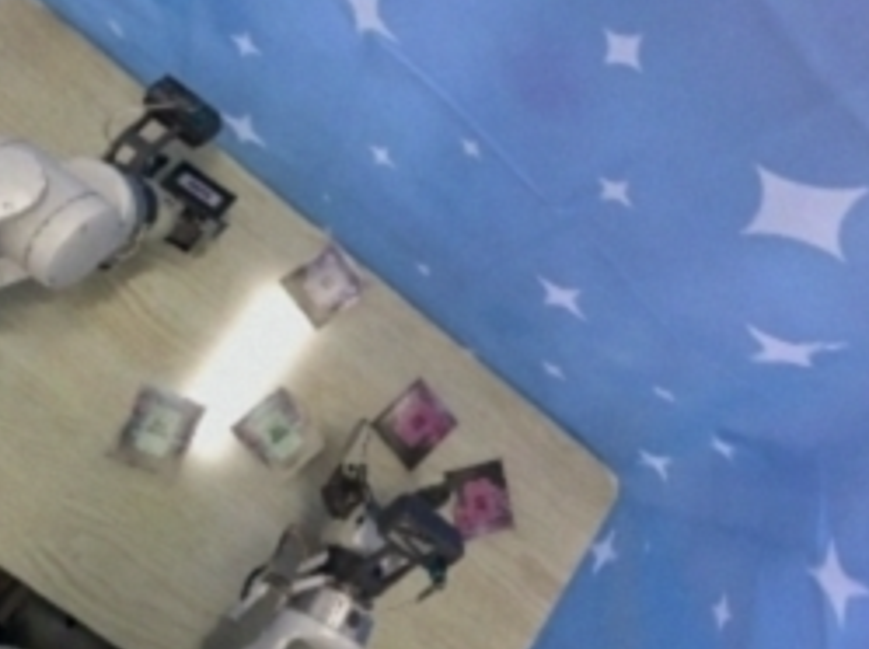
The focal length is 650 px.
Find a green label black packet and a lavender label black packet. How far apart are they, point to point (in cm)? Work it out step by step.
Green label black packet: pixel (169, 437), depth ≈ 73.2 cm
Lavender label black packet: pixel (326, 280), depth ≈ 80.4 cm
Offset in the image plane ≈ 24.7 cm
Depth offset = 80.4 − 73.2 = 7.2 cm
Straight-line distance = √(offset in the image plane² + depth offset²) = √(24.7² + 7.2²) = 25.7 cm
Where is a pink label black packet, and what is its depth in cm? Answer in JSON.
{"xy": [424, 420], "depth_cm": 81.3}
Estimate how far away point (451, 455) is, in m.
0.82
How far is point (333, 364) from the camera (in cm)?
79.8
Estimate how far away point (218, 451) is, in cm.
74.9
